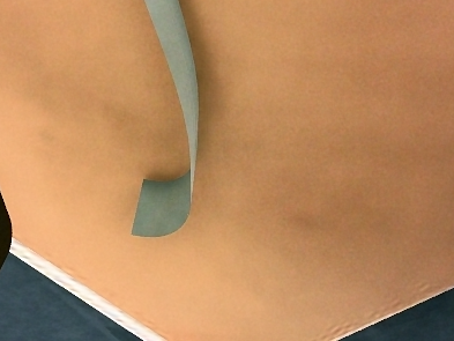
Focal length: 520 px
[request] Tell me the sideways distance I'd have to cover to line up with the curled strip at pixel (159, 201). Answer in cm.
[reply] Left by 2.0 centimetres
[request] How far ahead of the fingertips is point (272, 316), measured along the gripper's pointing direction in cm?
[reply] Roughly 2.8 centimetres
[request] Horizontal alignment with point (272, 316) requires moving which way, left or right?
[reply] Right
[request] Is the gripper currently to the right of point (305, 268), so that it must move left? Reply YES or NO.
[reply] NO
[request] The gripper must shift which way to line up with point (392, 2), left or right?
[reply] Right
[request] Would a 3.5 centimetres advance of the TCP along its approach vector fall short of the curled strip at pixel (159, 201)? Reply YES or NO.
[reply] NO
